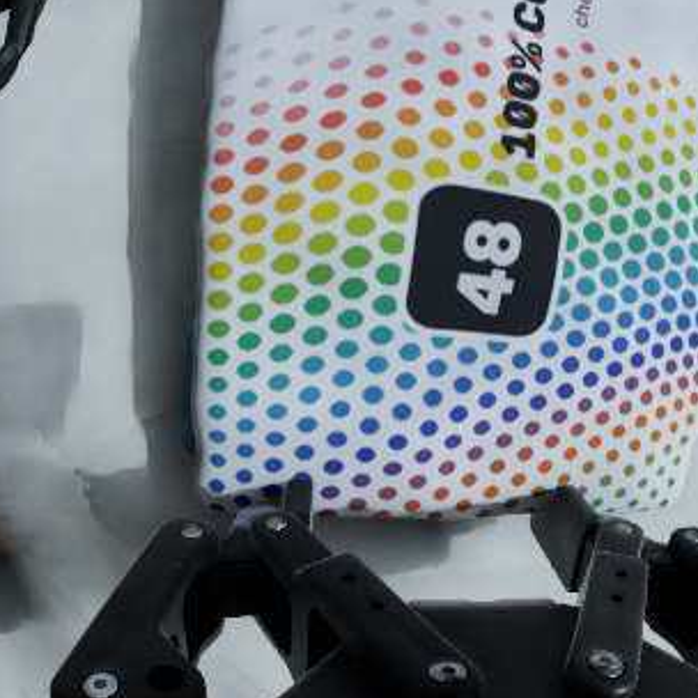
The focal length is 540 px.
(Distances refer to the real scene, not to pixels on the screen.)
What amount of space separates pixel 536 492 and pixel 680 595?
0.052 meters

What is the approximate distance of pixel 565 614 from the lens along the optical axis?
0.087 meters

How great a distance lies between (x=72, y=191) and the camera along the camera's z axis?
16.0 cm

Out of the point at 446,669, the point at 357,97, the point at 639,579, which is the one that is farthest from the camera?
the point at 357,97

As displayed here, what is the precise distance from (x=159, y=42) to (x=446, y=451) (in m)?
0.160

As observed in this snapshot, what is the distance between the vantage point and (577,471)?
14.5 cm

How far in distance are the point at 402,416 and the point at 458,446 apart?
1.7 centimetres

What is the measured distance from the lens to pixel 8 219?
16.1cm

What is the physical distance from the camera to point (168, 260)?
163 millimetres

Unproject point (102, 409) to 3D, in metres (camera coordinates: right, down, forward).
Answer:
(-0.083, 0.020, 0.170)

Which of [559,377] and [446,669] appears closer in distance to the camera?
[446,669]

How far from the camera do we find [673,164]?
0.129 metres

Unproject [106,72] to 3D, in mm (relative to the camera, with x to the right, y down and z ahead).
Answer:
(-82, -96, 157)

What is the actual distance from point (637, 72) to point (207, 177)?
118 millimetres

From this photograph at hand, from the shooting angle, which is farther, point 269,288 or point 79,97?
point 79,97

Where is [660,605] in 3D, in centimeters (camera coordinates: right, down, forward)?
(7.7, 6.2, 10.8)

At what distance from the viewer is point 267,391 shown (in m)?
0.137

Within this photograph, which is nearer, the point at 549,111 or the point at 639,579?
the point at 639,579

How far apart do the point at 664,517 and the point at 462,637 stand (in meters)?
0.145

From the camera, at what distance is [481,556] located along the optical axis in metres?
0.174

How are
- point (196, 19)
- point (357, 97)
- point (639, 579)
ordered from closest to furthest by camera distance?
point (639, 579) < point (357, 97) < point (196, 19)

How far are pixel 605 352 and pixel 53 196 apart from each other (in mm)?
178

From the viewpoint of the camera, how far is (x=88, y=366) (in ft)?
0.550
